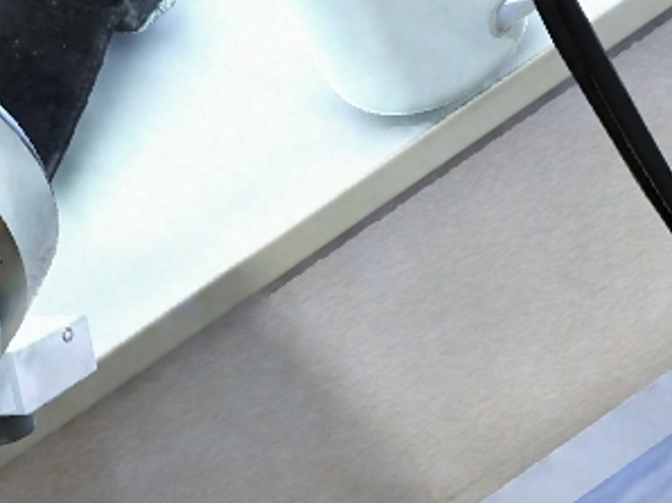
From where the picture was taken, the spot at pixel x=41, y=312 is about 1.8 m away.
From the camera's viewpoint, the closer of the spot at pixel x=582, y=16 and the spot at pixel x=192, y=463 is the spot at pixel x=582, y=16.
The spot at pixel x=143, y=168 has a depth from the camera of 1.9 m.
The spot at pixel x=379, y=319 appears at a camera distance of 1.8 m.
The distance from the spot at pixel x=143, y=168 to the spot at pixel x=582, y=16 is 0.9 m.
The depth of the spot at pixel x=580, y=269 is 1.9 m.
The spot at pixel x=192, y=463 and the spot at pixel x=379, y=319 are 0.1 m apart.
